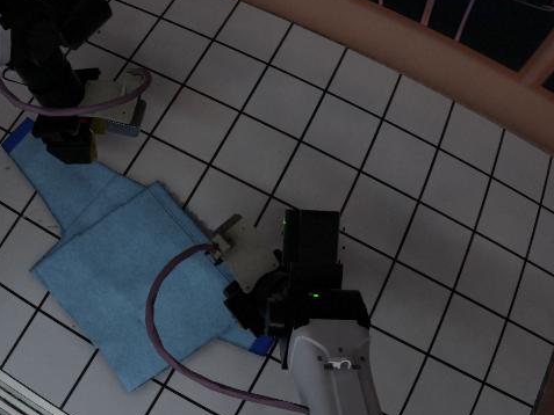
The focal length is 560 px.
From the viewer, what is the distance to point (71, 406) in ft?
2.148

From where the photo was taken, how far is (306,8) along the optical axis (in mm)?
874

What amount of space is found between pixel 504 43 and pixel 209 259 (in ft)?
1.720

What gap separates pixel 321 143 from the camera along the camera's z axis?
0.829 m

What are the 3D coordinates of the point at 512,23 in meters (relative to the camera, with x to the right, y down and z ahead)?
(0.342, -0.249, 0.712)

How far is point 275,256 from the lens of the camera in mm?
644

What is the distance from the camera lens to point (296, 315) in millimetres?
444

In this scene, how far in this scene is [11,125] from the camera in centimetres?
77.3

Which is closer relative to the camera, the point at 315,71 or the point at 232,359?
the point at 232,359

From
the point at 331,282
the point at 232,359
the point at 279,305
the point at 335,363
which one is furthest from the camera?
the point at 232,359

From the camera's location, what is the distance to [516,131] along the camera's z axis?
910mm

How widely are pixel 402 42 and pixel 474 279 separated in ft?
1.248

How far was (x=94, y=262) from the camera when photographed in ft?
2.339

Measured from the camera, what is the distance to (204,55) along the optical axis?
856 millimetres

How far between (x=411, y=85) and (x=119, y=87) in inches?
19.35

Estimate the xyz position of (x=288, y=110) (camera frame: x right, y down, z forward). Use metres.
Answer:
(0.019, -0.147, 0.840)

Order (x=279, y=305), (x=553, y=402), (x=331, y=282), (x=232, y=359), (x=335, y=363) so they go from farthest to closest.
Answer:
1. (x=553, y=402)
2. (x=232, y=359)
3. (x=331, y=282)
4. (x=279, y=305)
5. (x=335, y=363)

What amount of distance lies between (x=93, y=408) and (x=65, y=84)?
16.21 inches

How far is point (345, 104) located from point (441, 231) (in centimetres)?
24.3

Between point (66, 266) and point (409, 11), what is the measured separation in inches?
24.19

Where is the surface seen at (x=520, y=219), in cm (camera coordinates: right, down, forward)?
(39.1, 2.3, 83.3)

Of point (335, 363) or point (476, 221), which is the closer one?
point (335, 363)

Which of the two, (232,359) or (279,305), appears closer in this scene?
(279,305)
